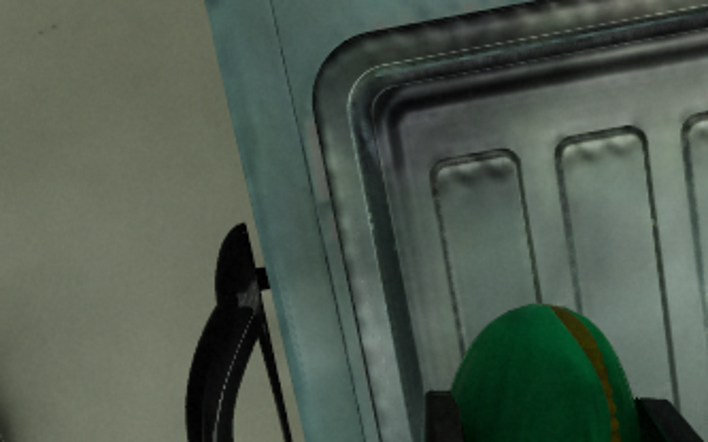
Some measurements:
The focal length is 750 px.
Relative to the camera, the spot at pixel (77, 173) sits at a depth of 42 centimeters.
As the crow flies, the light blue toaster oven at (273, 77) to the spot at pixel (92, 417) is 32 centimeters.
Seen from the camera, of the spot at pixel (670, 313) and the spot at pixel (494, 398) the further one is the spot at pixel (670, 313).
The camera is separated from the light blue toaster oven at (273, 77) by 20 centimeters.
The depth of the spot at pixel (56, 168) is 42 centimeters.
